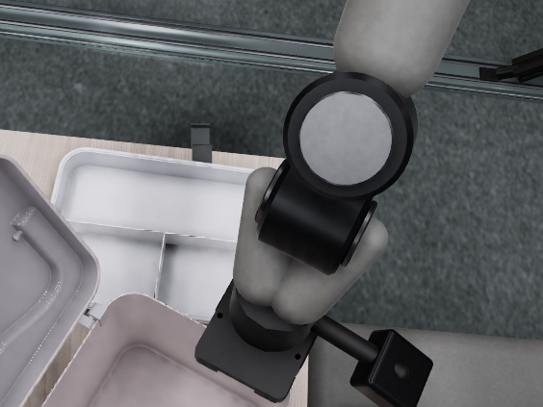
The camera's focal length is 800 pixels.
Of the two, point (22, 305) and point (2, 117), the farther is point (2, 117).
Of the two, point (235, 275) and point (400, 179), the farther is point (400, 179).
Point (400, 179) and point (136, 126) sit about 0.52 meters from each other.
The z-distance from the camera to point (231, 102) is 1.59 meters.
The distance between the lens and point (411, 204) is 1.54 meters.
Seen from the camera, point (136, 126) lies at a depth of 1.54 meters.
